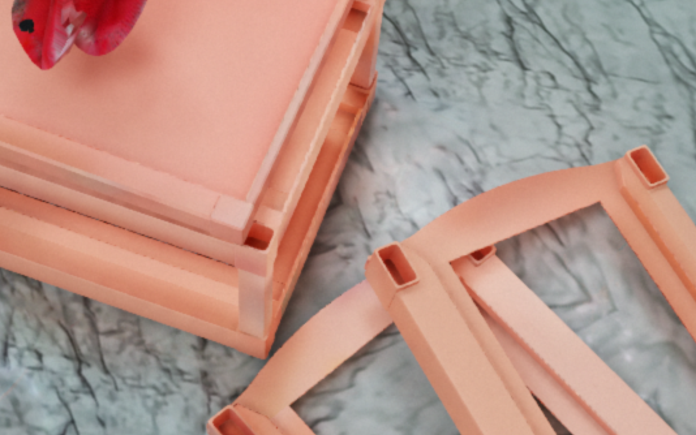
Need depth of the red cloth @ column 95, row 1 from the camera.
Options: 1.9 m | 1.1 m | 3.1 m
Answer: 1.1 m
Tell me the distance from the viewpoint to the orange leg @ column 250, row 310.
Options: 0.3 m | 0.6 m | 2.7 m | 1.3 m
Answer: 1.3 m
I want the one farther from the camera, the spot at column 84, row 153 or the spot at column 127, row 305.
Options: the spot at column 127, row 305 | the spot at column 84, row 153
Answer: the spot at column 127, row 305
Give me the range from the camera to the spot at column 154, row 95.
Options: 1.2 m | 2.4 m
Answer: 1.2 m
Estimate how far the red cloth @ column 95, row 1 lies from the orange leg @ column 250, row 310 in the physical scene.
Options: 0.3 m | 0.6 m | 0.1 m
Answer: 0.3 m
please estimate depth for the spot at column 296, row 158
Options: 0.8 m | 1.2 m
Answer: 1.2 m
Tell me the distance from the viewpoint to the spot at column 85, row 43.
Options: 1.9 m | 3.1 m | 1.1 m
Answer: 1.1 m
